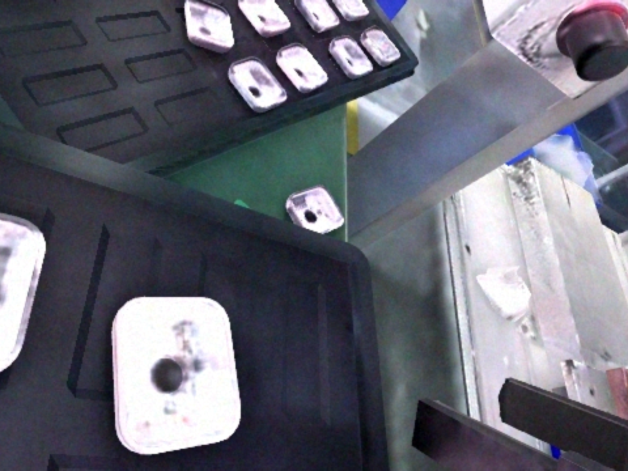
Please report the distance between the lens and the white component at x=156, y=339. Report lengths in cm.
14.6 centimetres
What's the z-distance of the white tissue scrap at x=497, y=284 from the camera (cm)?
42.9 centimetres
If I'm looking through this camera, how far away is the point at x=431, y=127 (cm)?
46.1 centimetres
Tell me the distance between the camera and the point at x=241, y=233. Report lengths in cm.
18.5 centimetres
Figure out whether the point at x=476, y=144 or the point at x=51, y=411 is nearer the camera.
The point at x=51, y=411
